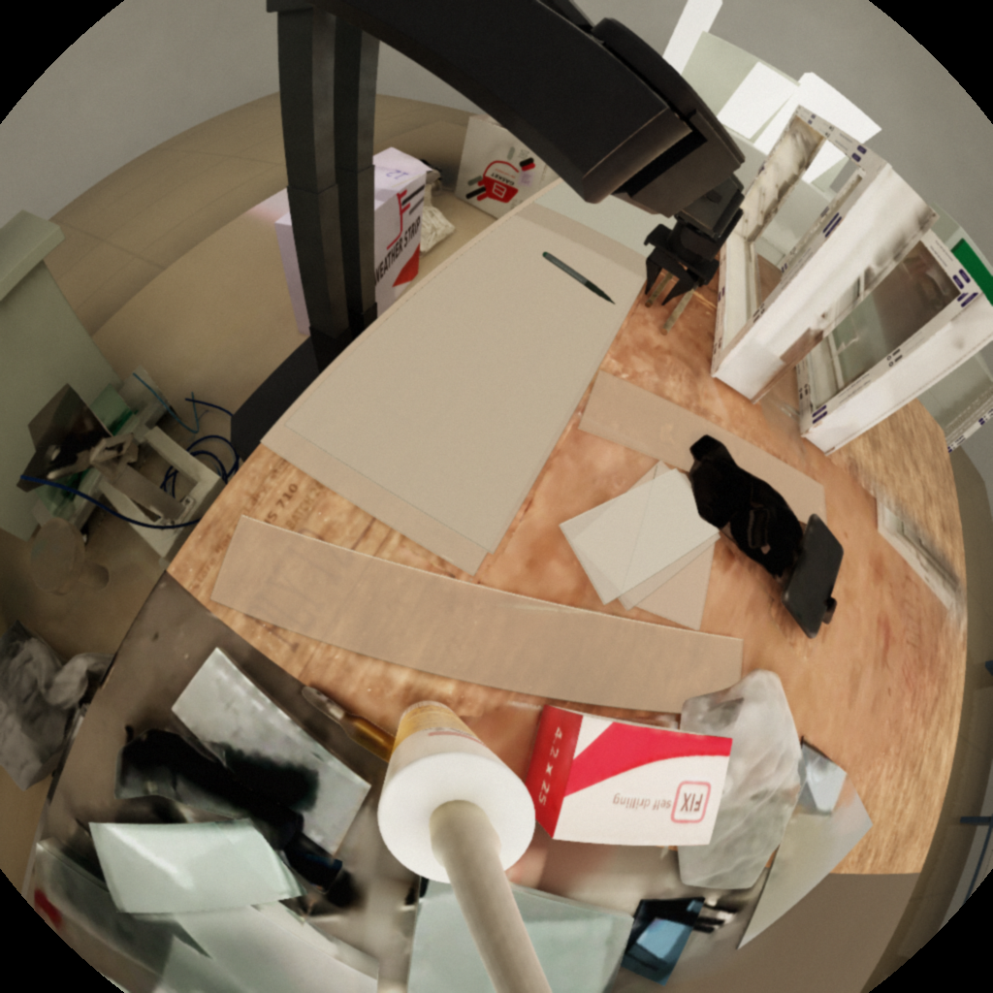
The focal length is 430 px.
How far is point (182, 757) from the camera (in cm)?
23.0
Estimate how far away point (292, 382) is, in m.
1.150
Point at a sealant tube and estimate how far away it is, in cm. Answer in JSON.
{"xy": [425, 745], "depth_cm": 12.6}
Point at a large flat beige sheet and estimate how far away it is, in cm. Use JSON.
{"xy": [447, 442], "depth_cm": 39.2}
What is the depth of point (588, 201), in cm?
22.5
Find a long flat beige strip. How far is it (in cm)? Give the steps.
Pixel: (426, 611)
Edge pixels: (464, 681), (488, 586)
Size in the image = √((488 − 464)² + (681 − 586)²) = 98 px
Real size ≈ 8.1 cm
Depth = focal length × real size / size in the image = 430 × 8.1 / 98 = 35.5 cm
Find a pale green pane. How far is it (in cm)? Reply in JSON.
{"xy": [205, 882], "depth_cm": 17.6}
